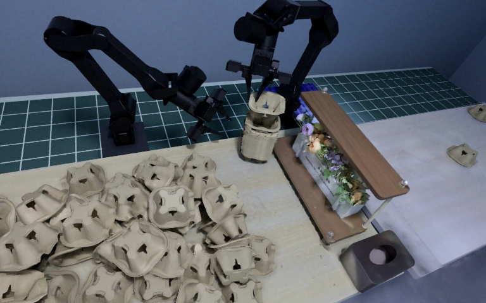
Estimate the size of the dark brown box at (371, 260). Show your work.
Real span ~ 17.3 cm
Opposite edges: (347, 273), (403, 244)
Apparent span = sqrt((403 - 347)**2 + (273 - 244)**2) = 63 px
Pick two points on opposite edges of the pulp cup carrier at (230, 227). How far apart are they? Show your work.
Real span ~ 10.3 cm
Opposite edges: (206, 235), (245, 223)
Apparent span = sqrt((245 - 206)**2 + (235 - 223)**2) = 41 px
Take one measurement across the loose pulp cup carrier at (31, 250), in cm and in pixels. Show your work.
Real span ~ 8.5 cm
Opposite edges: (31, 223), (31, 267)
Apparent span = 267 - 223 = 44 px
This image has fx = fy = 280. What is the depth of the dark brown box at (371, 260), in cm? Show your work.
Distance = focal length * real span / apparent span = 280 * 17.3 / 63 = 76.9 cm
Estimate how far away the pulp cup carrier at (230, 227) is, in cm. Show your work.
Distance = focal length * real span / apparent span = 280 * 10.3 / 41 = 70.3 cm
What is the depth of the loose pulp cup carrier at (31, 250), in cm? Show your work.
Distance = focal length * real span / apparent span = 280 * 8.5 / 44 = 54.1 cm
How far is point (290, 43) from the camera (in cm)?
176.7
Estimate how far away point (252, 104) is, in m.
0.82
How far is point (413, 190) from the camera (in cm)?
101.2
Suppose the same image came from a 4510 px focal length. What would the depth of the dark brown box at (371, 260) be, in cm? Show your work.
Distance = focal length * real span / apparent span = 4510 * 17.3 / 63 = 1238.5 cm
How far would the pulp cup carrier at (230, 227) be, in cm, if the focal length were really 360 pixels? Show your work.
Distance = focal length * real span / apparent span = 360 * 10.3 / 41 = 90.4 cm
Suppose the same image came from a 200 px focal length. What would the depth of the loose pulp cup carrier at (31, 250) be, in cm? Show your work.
Distance = focal length * real span / apparent span = 200 * 8.5 / 44 = 38.6 cm
